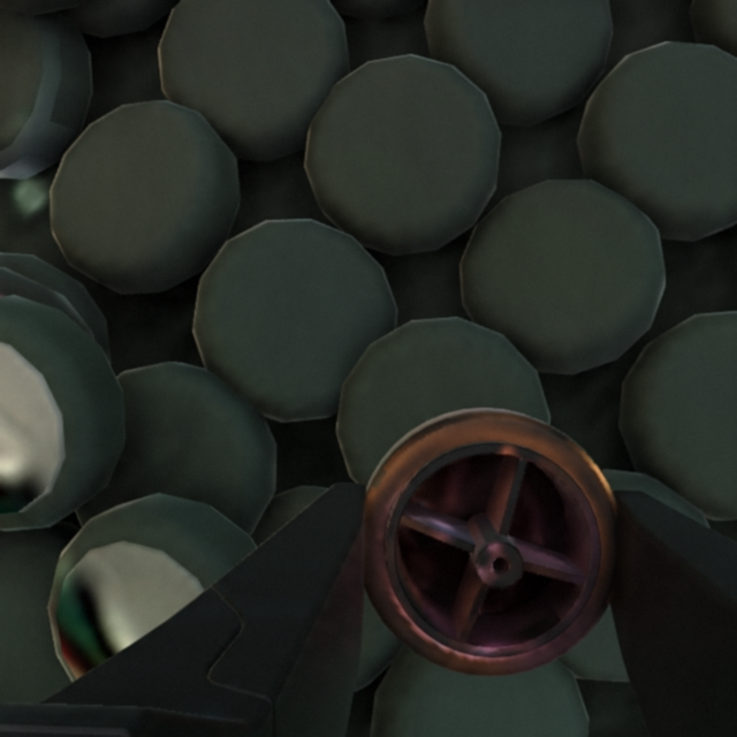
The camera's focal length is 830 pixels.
Prompt: What is the Euclidean distance between the spot at pixel column 297, row 160 and the spoked hub located at column 526, row 542? Use centimeters.
Response: 12.2 cm

Prompt: Which is nearer to the camera, would you say: the spot at pixel column 297, row 160 or the spoked hub located at column 526, row 542?
Response: the spoked hub located at column 526, row 542

Prompt: Which one is more distant from the lens: the spot at pixel column 16, row 116 or the spot at pixel column 705, row 557?
Response: the spot at pixel column 16, row 116

Prompt: Depth ordering question: the spot at pixel column 598, row 613 in front of the spot at pixel column 590, row 683 relative to the camera? (Y/N)
Response: Y

Prompt: Say the depth of the spot at pixel column 426, row 355. Use centimeters.
Response: 16.5 cm

